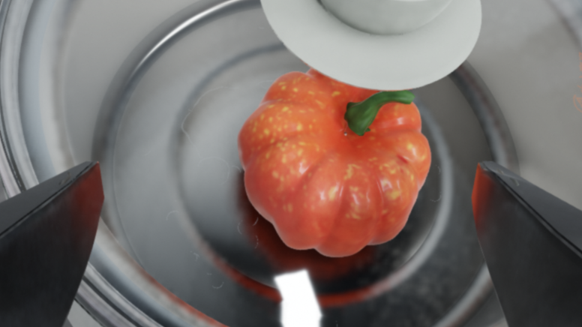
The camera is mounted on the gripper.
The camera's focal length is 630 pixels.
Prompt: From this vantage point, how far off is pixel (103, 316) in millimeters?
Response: 163

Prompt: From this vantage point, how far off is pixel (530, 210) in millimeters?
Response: 103

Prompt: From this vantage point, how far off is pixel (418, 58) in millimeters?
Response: 180

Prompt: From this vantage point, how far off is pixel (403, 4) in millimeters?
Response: 162

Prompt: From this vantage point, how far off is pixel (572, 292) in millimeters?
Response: 90

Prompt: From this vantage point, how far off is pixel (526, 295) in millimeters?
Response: 105

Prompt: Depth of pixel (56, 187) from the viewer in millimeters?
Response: 113

